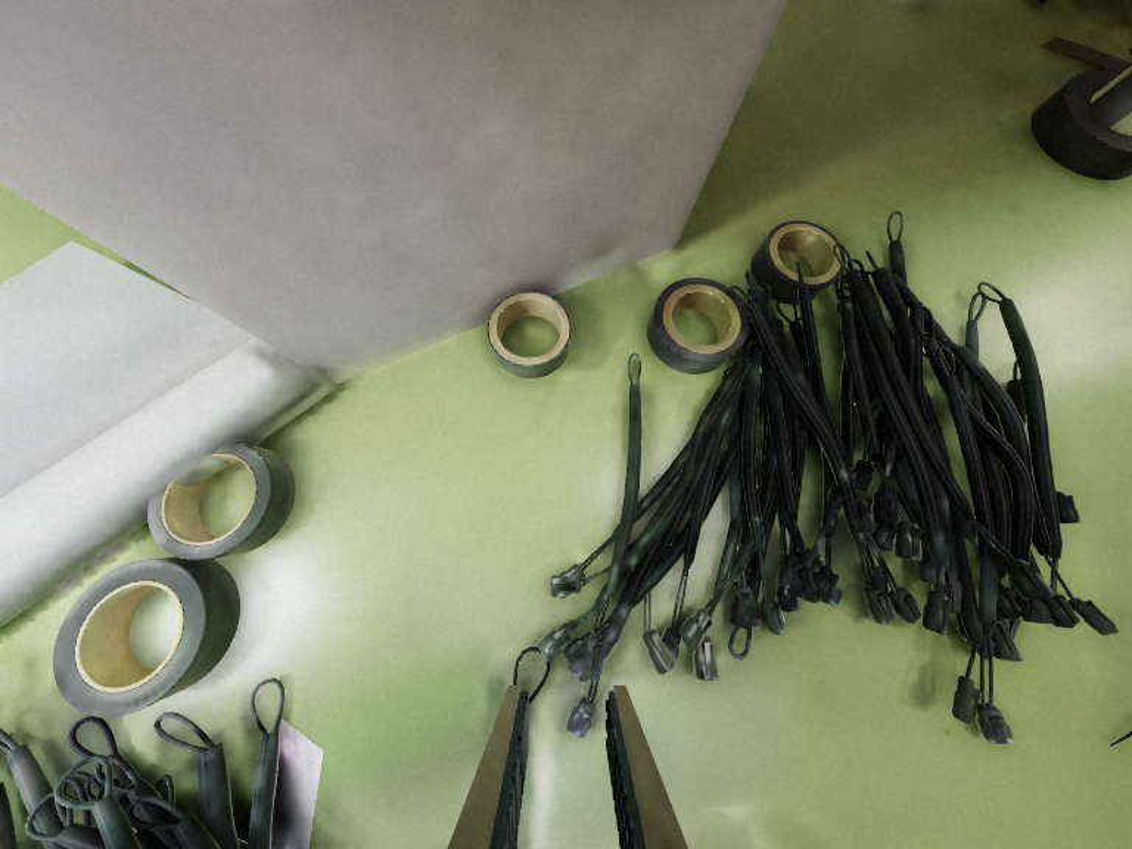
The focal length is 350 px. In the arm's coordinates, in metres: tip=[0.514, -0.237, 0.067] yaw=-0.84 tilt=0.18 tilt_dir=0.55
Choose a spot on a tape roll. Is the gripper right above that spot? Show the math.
Tape roll: pixel (273, 503)
Spot straight below the gripper: (563, 661)
Gap right in the picture ≈ -0.138 m
Gap up in the picture ≈ 0.072 m
Picture right, in the arm's axes = (cos(yaw), sin(yaw)) = (cos(-0.84), sin(-0.84)) = (0.667, -0.745)
Picture up, in the arm's axes = (-sin(yaw), cos(yaw)) = (0.745, 0.667)
Move = gap right · picture right + gap up · picture up = -0.138 · (0.667, -0.745) + 0.072 · (0.745, 0.667) = (-0.038, 0.151) m
Goal = tip + move = (0.514, -0.237) + (-0.038, 0.151) = (0.476, -0.086) m
Length of the move = √((-0.038)² + 0.151²) = 0.156 m
Lined up (within 0.02 m)? 0.156 ≥ 0.02, so no
